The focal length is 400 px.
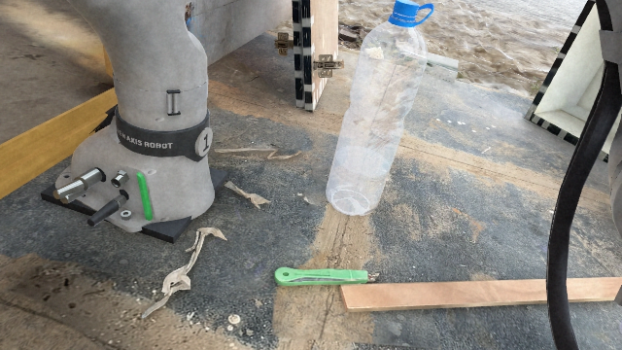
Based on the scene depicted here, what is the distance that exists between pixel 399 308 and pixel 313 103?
560 mm

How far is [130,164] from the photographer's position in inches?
20.22

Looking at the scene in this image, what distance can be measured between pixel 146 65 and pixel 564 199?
0.441m

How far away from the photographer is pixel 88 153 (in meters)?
0.542

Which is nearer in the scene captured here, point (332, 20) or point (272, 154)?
point (272, 154)

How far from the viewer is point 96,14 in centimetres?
36.4

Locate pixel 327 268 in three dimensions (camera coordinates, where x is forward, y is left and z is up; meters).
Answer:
(0.541, -0.022, -0.126)

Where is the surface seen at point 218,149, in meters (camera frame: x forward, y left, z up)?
(0.740, 0.171, 0.047)

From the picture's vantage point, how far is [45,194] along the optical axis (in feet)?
1.832

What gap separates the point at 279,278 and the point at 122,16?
340mm

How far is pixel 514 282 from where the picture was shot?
1.918 ft

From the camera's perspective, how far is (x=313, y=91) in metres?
0.935

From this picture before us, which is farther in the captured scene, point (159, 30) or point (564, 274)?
point (159, 30)

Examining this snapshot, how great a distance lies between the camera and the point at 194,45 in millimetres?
456

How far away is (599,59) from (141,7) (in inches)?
51.15

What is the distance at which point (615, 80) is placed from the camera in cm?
37.2

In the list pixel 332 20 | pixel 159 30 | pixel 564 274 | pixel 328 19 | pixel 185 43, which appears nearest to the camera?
pixel 564 274

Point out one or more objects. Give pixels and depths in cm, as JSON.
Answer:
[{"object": "light wooden strip", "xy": [478, 296], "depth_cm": 55.0}, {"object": "green utility knife", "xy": [347, 275], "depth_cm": 53.7}, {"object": "beige twisted strip", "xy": [177, 277], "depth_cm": 49.0}, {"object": "clear water bottle", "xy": [373, 83], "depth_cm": 52.8}, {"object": "cabinet door", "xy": [299, 64], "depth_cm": 89.9}]
